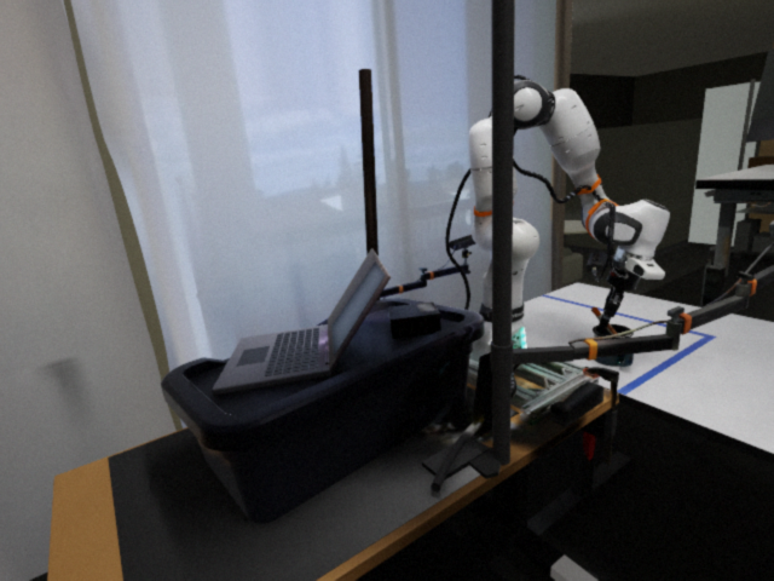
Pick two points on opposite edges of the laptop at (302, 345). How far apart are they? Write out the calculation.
Real span ≈ 34.7 cm
Edge pixels: (234, 392), (384, 289)
Span in the image = √((384 - 234)² + (392 - 289)²) = 182 px
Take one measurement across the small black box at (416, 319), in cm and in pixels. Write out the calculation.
Real span ≈ 11.5 cm
Edge pixels: (390, 323), (440, 316)
Span in the image = √((440 - 390)² + (323 - 316)²) = 50 px
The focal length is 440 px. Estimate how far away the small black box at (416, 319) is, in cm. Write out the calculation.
Depth = focal length · real span / span in the image = 440 · 11.5 / 50 = 101.2 cm
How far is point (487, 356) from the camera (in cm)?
94.6
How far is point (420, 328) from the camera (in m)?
1.013
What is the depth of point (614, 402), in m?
1.077
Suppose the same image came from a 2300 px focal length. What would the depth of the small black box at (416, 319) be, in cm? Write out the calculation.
Depth = focal length · real span / span in the image = 2300 · 11.5 / 50 = 529.0 cm
